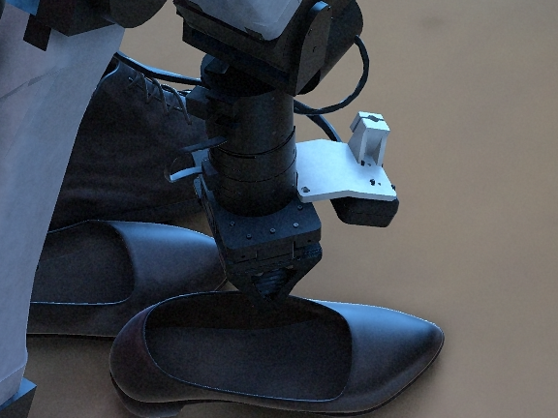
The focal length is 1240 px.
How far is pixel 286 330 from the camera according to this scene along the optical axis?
37.03 inches

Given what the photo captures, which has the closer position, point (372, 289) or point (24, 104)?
point (24, 104)

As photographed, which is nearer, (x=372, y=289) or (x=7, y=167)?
(x=7, y=167)

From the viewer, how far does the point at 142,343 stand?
0.85 metres

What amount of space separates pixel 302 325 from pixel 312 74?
0.27m

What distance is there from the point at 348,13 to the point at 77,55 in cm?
35.7

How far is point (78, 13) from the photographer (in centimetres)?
45.8

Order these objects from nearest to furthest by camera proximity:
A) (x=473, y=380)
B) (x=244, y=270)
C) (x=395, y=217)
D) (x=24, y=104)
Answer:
(x=24, y=104)
(x=244, y=270)
(x=473, y=380)
(x=395, y=217)

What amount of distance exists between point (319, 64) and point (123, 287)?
0.987 ft

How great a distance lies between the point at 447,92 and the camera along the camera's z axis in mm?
1101

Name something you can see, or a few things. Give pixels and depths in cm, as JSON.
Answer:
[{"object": "black pump shoe", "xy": [157, 373], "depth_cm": 84.2}]

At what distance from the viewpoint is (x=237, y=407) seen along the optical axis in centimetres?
91.8

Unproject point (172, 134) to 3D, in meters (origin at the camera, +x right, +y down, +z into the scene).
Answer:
(-0.083, -0.059, 0.973)

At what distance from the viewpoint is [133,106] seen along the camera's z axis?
37.38 inches

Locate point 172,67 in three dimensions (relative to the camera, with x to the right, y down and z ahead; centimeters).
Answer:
(-9.4, -12.6, 110.0)

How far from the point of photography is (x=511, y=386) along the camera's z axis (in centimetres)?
94.0

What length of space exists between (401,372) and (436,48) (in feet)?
1.14

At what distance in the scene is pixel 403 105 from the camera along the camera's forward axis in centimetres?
108.9
